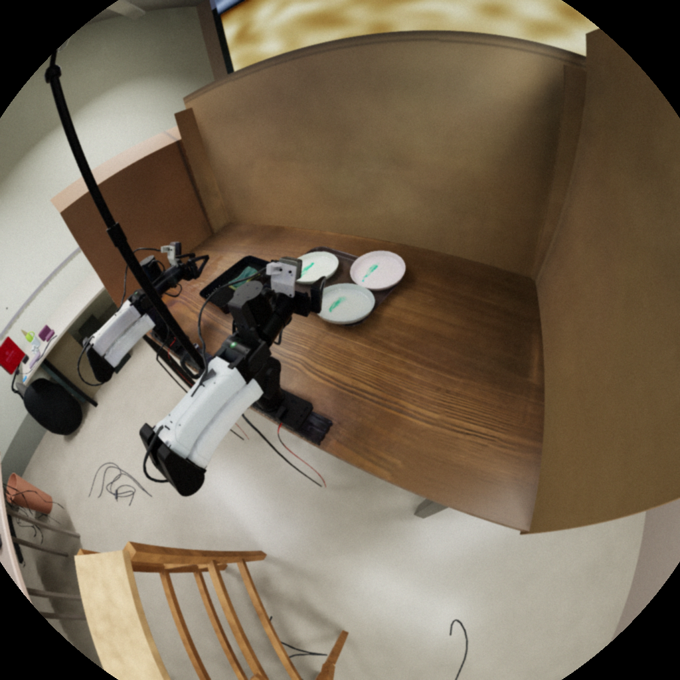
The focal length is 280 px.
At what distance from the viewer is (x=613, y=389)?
28.1 centimetres

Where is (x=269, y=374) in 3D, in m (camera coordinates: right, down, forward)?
(-0.137, 0.066, 0.526)

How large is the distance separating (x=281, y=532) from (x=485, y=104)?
5.788 ft

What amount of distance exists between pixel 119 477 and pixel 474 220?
7.622ft

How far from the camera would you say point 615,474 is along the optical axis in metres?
0.215

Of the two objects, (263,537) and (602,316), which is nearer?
(602,316)

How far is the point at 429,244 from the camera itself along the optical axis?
0.976 meters

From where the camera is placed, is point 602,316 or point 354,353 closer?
point 602,316

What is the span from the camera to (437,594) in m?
0.775

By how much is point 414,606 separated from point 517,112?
5.773 ft

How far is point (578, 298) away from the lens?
0.464 metres

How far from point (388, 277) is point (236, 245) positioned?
79.6cm

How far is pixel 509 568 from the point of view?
767 millimetres

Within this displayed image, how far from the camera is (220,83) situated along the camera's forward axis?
0.769 meters

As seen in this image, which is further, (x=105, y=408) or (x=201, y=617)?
(x=105, y=408)

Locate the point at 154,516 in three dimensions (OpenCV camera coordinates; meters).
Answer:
(-1.040, 0.992, 1.103)

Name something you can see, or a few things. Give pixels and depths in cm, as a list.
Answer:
- white dirty plate [377,272]: 91.0 cm

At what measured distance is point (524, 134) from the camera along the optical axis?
1.672 ft
